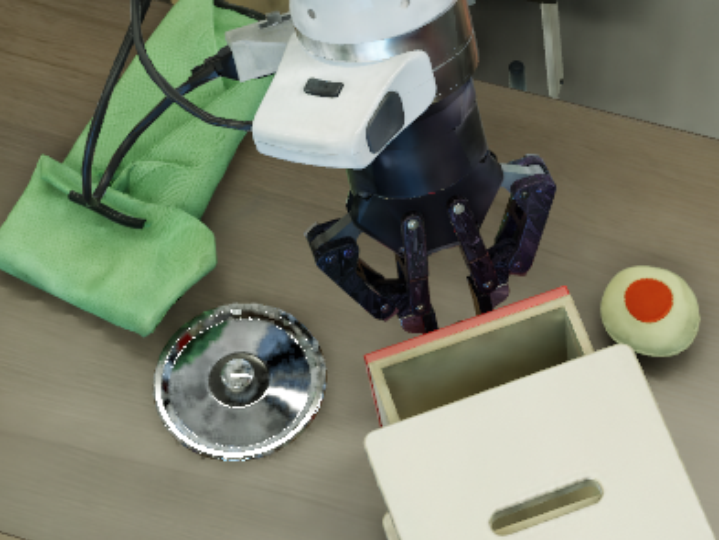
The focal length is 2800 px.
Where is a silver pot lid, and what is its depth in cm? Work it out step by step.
Position in the image: (213, 381)
Edge pixels: (154, 399), (325, 365)
Size in pixels = sqrt((325 - 154)**2 + (399 - 365)**2) = 174 px
Actual size ~ 9.9 cm
Distance from the camera = focal length * actual size / size in pixels = 2800 * 9.9 / 174 = 159.3 cm
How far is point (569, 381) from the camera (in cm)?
144.7
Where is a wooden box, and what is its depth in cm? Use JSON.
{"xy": [536, 440], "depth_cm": 143.5}
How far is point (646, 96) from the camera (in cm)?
246.6
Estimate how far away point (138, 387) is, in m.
1.595
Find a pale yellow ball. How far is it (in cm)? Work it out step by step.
Position in the image: (648, 304)
Edge pixels: (605, 287), (696, 333)
Size in pixels = sqrt((696 - 605)**2 + (333 - 287)**2) = 102 px
Actual size ~ 5.7 cm
Distance from the camera = focal length * actual size / size in pixels = 2800 * 5.7 / 102 = 156.5 cm
